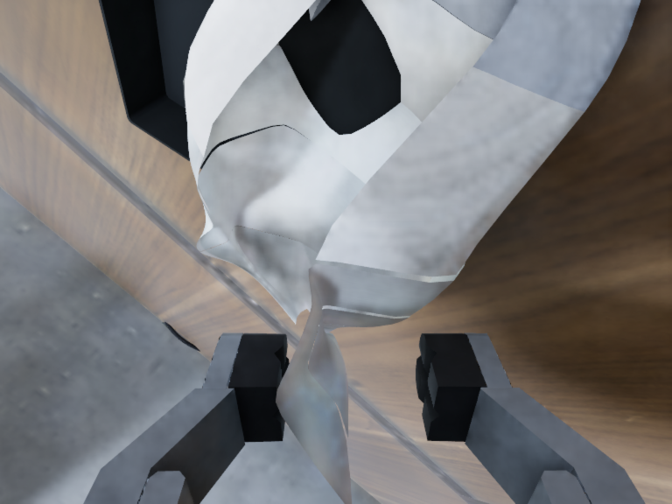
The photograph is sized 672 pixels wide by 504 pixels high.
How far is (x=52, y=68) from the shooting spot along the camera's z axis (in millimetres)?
191

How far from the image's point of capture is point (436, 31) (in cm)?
8.0

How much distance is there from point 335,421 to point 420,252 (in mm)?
45

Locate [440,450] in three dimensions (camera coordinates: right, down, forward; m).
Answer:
(0.072, 0.137, 0.282)

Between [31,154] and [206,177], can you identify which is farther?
[31,154]

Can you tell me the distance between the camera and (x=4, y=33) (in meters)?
0.191

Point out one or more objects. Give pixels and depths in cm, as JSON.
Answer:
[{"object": "white tissue", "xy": [444, 150], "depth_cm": 6.1}]

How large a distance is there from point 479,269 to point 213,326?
10.73 inches

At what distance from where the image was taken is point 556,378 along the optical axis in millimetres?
160

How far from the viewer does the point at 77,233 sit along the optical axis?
37.0 cm

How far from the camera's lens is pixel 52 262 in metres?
0.408

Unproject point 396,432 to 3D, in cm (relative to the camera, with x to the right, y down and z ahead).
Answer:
(4.5, 13.4, 30.3)

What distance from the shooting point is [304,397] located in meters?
0.079

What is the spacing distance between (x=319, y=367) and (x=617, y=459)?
16.3 cm

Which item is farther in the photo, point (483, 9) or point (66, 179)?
point (66, 179)

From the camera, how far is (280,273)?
14.0 cm

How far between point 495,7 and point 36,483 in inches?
19.09

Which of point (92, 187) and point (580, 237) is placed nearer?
point (580, 237)
